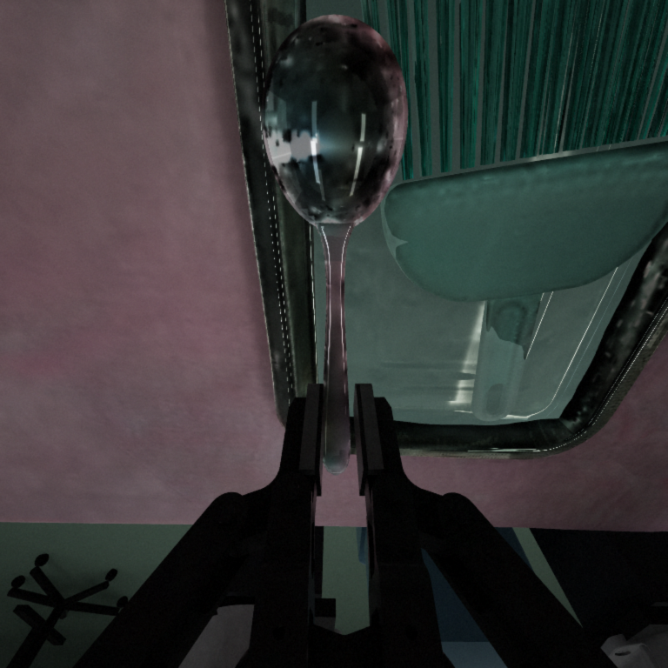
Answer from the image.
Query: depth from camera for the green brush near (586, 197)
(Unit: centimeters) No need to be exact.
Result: 12
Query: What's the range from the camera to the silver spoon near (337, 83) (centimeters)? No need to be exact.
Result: 7
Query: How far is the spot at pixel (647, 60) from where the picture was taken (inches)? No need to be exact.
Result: 4
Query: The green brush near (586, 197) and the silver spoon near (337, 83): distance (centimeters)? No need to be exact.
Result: 11
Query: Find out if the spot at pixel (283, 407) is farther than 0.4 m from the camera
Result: Nope
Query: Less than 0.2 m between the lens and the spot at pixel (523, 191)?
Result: Yep
